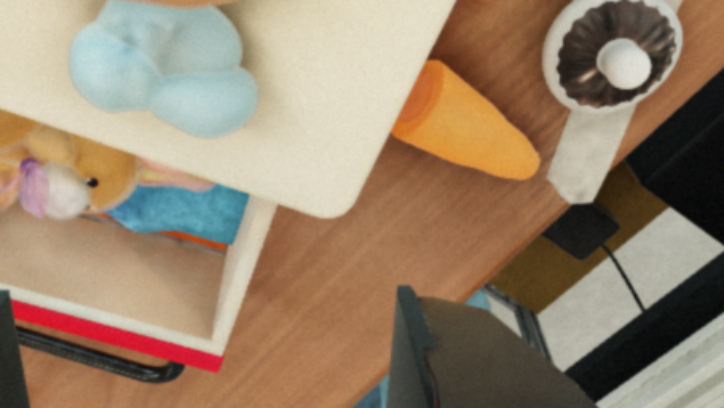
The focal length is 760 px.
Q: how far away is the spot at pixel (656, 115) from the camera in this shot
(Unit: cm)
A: Somewhere near 31.2 cm.
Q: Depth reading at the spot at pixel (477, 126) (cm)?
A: The spot at pixel (477, 126) sits about 28.2 cm away.
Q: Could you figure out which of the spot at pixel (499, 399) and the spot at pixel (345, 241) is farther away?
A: The farther one is the spot at pixel (345, 241).
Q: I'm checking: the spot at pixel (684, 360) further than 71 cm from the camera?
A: no
